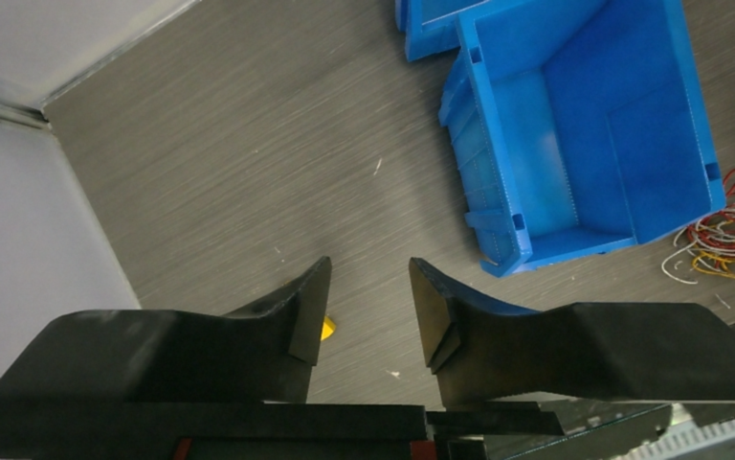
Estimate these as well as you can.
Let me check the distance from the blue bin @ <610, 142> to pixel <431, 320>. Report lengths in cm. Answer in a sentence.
Taking depth into account, the blue bin @ <610, 142> and pixel <431, 320> are 27 centimetres apart.

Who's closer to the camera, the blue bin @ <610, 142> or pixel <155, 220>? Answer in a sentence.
Between the blue bin @ <610, 142> and pixel <155, 220>, the one more in the foreground is the blue bin @ <610, 142>.

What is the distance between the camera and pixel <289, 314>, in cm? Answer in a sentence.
Pixel <289, 314> sits 8 centimetres from the camera.

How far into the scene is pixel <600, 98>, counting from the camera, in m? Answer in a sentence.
In this image, the depth of pixel <600, 98> is roughly 0.21 metres.

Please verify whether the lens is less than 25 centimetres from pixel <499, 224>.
Yes.

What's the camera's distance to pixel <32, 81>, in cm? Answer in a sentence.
The range from the camera to pixel <32, 81> is 33 centimetres.

